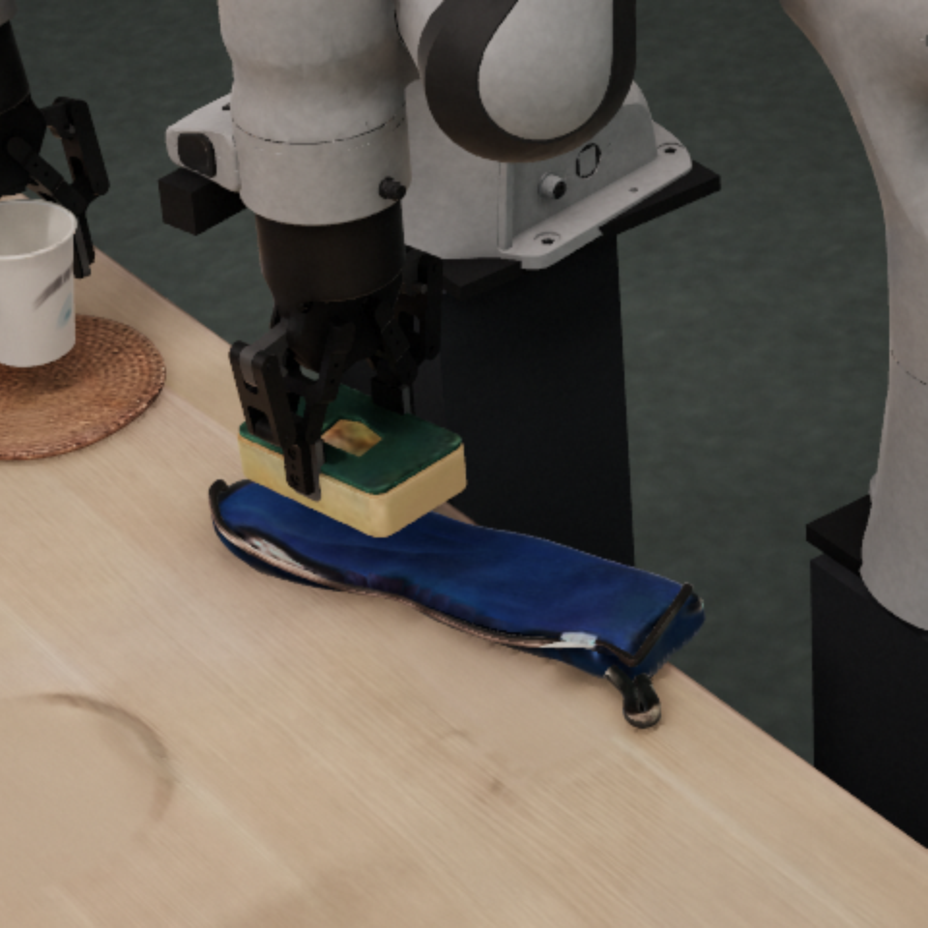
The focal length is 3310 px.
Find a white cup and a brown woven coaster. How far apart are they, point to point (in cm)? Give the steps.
White cup: pixel (6, 279), depth ≈ 192.5 cm
Brown woven coaster: pixel (26, 406), depth ≈ 197.7 cm
Offset across the image ≈ 7.4 cm
Depth offset = 197.7 - 192.5 = 5.2 cm
Distance = √(offset across the image² + depth offset²) = √(7.4² + 5.2²) = 9.0 cm
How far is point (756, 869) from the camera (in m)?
1.584
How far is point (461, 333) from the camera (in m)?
2.073
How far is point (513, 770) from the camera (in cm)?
166.2
